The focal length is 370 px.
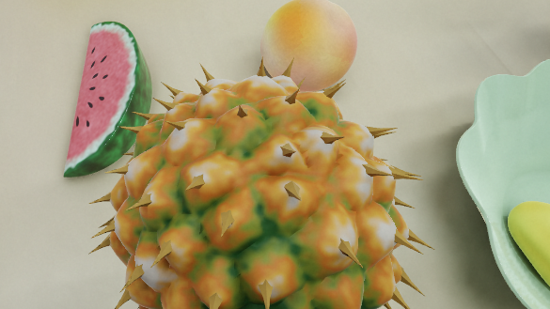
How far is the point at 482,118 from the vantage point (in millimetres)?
297

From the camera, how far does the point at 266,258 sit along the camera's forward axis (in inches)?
3.32

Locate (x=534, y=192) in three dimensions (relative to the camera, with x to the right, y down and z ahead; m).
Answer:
(0.189, 0.026, 0.336)

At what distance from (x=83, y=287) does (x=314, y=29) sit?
23.9cm

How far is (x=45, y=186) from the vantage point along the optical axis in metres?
0.24

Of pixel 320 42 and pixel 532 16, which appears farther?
pixel 532 16

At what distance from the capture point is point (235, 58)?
34.2 cm

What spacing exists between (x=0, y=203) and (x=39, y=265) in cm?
5.5

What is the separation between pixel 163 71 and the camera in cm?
31.6

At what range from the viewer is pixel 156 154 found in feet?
0.32

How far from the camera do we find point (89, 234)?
0.24 metres

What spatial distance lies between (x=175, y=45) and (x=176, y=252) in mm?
288

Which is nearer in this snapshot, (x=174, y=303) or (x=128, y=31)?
(x=174, y=303)

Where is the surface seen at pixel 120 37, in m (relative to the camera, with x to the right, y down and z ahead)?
(-0.132, -0.100, 0.291)

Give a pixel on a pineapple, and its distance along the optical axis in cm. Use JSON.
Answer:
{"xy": [228, 233], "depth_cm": 8.3}

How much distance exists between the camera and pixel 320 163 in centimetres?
9.3

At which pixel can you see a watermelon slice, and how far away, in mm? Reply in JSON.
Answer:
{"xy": [108, 86], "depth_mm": 269}

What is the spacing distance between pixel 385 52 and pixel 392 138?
0.10m

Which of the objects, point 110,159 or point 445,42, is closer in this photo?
point 110,159
